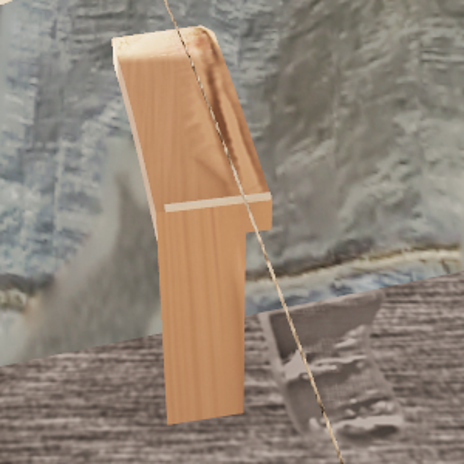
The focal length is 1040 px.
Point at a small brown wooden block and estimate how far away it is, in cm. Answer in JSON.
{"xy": [209, 201], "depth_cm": 46.5}
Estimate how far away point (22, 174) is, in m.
1.26
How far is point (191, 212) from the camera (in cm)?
46.7
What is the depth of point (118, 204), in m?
1.35
